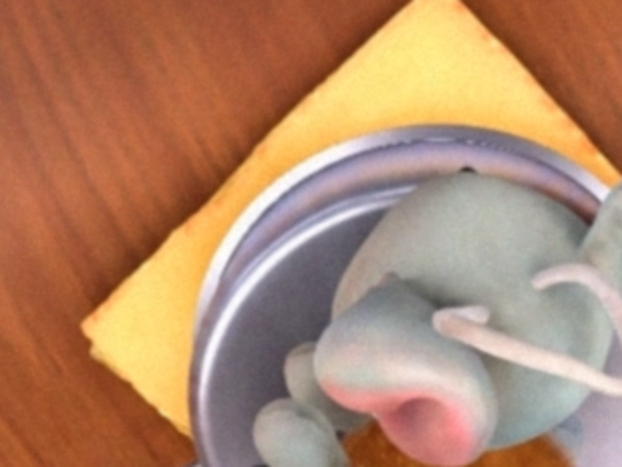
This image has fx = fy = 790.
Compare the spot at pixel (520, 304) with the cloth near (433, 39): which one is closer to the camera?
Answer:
the spot at pixel (520, 304)
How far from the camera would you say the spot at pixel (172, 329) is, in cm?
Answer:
16.1 cm
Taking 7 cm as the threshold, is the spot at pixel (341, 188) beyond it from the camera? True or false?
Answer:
true
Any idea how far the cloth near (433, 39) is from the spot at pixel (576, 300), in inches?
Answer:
2.8 in
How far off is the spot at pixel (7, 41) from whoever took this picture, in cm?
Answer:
15.8 cm
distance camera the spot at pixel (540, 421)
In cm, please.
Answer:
8.9 cm
